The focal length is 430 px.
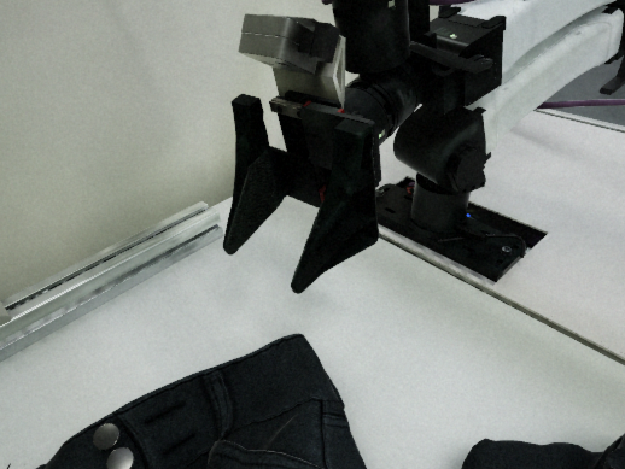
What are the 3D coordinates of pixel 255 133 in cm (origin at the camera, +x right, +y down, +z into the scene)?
(-4.4, -7.8, 33.5)

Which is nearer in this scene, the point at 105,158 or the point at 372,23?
the point at 372,23

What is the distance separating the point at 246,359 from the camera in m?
0.357

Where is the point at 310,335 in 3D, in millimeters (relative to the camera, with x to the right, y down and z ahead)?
(-2, 101, 428)

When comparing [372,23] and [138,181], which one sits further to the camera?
[138,181]

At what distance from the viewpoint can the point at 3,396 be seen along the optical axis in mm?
387

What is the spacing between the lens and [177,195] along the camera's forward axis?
619 mm

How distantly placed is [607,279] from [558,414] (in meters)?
0.181

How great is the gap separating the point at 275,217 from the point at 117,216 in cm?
20.8

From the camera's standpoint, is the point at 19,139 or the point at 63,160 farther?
the point at 63,160

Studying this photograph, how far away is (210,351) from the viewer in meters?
0.417

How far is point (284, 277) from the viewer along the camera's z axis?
496mm

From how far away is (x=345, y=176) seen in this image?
29.0 cm

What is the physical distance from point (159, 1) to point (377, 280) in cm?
40.2

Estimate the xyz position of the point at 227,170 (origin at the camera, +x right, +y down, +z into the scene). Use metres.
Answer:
(-0.130, -0.097, 0.662)

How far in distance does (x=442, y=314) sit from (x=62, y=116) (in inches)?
18.11

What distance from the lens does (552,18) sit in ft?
1.369

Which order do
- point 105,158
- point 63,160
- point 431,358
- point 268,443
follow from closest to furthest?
point 268,443
point 431,358
point 63,160
point 105,158

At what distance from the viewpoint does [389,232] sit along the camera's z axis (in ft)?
1.789

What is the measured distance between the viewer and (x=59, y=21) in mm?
438

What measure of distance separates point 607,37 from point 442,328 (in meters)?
0.352

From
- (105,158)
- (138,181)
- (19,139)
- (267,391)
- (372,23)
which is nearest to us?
(372,23)

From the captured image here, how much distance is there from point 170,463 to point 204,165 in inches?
16.60
